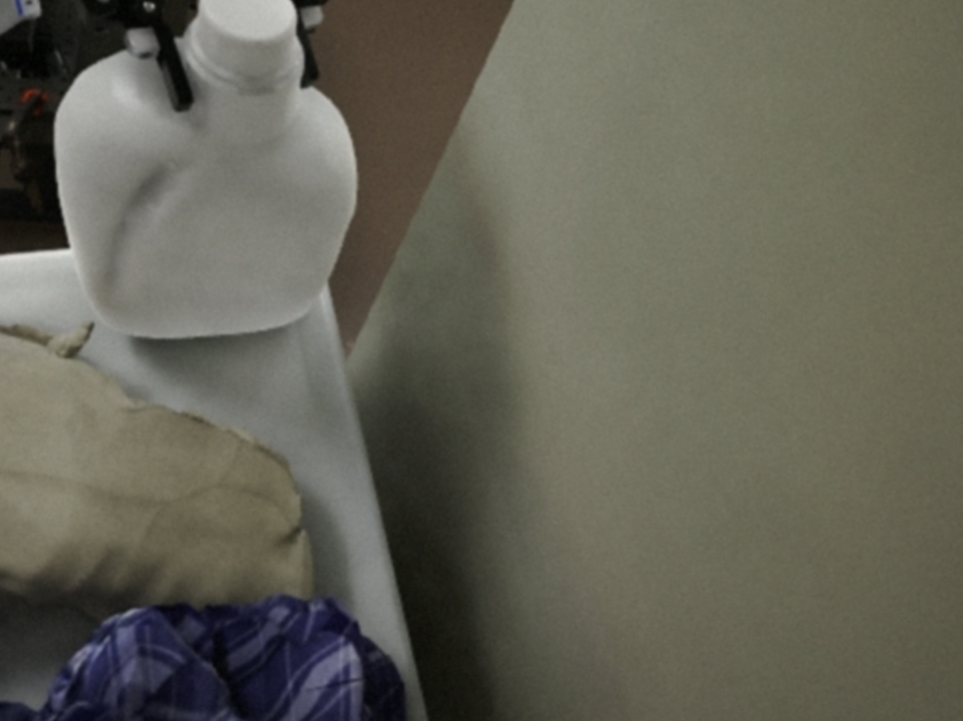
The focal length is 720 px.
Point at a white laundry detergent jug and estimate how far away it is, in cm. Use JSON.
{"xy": [213, 173], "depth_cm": 38.7}
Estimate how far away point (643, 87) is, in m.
0.372
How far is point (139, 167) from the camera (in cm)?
37.8
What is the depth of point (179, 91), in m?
0.344
